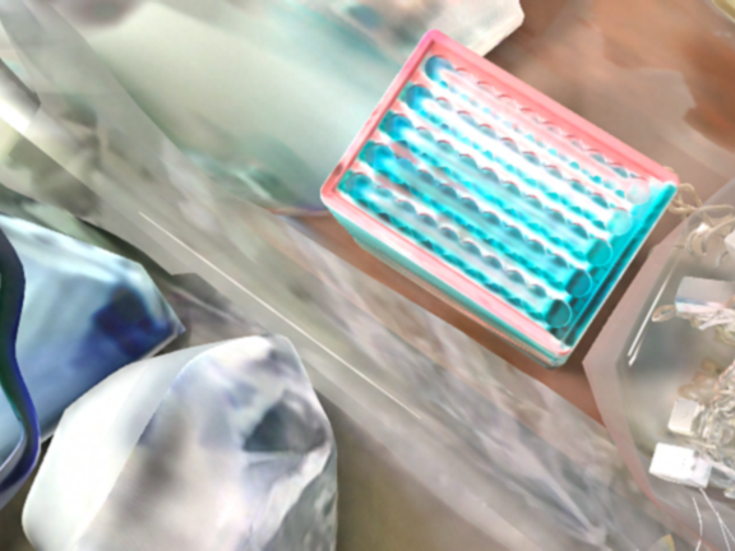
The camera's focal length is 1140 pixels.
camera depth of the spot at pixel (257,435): 0.541 m
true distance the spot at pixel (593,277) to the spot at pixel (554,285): 0.017 m
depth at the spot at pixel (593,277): 0.484 m
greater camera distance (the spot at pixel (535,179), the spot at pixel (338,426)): the spot at pixel (338,426)
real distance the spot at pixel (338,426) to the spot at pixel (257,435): 0.056 m
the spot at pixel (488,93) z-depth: 0.503 m
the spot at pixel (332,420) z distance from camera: 0.582 m
